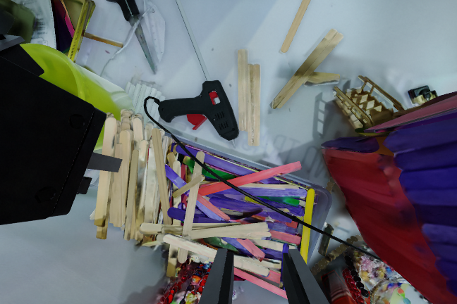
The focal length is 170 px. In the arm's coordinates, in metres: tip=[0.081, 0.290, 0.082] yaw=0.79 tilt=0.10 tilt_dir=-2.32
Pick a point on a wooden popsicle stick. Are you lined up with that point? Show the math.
Wooden popsicle stick: at (158, 137)
Spot straight below the gripper: (261, 188)
Error right in the picture ≈ -0.116 m
Error up in the picture ≈ 0.059 m
Picture right, in the arm's axes = (cos(yaw), sin(yaw)) = (cos(0.79), sin(0.79)) = (0.704, 0.710)
Picture up, in the arm's axes = (-sin(yaw), cos(yaw)) = (-0.710, 0.704)
Move = error right × picture right + error up × picture up = -0.116 × (0.704, 0.710) + 0.059 × (-0.710, 0.704) = (-0.124, -0.041) m
New position = tip + move = (0.081, 0.290) + (-0.124, -0.041) = (-0.043, 0.249) m
Distance to move = √((-0.124)² + (-0.041)²) = 0.131 m
Lined up (within 0.02 m)? 0.131 ≥ 0.02, so no
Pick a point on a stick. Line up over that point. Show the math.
Stick: at (103, 203)
Spot straight below the gripper: (261, 188)
Error right in the picture ≈ -0.153 m
Error up in the picture ≈ -0.006 m
Picture right, in the arm's axes = (cos(yaw), sin(yaw)) = (cos(0.79), sin(0.79)) = (0.704, 0.710)
Picture up, in the arm's axes = (-sin(yaw), cos(yaw)) = (-0.710, 0.704)
Move = error right × picture right + error up × picture up = -0.153 × (0.704, 0.710) + (-0.006) × (-0.710, 0.704) = (-0.103, -0.113) m
New position = tip + move = (0.081, 0.290) + (-0.103, -0.113) = (-0.022, 0.177) m
Distance to move = √((-0.103)² + (-0.113)²) = 0.153 m
Lined up before the move (within 0.02 m)? 0.153 ≥ 0.02, so no
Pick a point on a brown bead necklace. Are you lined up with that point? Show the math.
Brown bead necklace: at (328, 257)
Spot straight below the gripper: (261, 188)
Error right in the picture ≈ 0.100 m
Error up in the picture ≈ -0.122 m
Picture right, in the arm's axes = (cos(yaw), sin(yaw)) = (cos(0.79), sin(0.79)) = (0.704, 0.710)
Picture up, in the arm's axes = (-sin(yaw), cos(yaw)) = (-0.710, 0.704)
Move = error right × picture right + error up × picture up = 0.100 × (0.704, 0.710) + (-0.122) × (-0.710, 0.704) = (0.157, -0.015) m
New position = tip + move = (0.081, 0.290) + (0.157, -0.015) = (0.238, 0.275) m
Distance to move = √(0.157² + (-0.015)²) = 0.158 m
Lined up (within 0.02 m)? 0.158 ≥ 0.02, so no
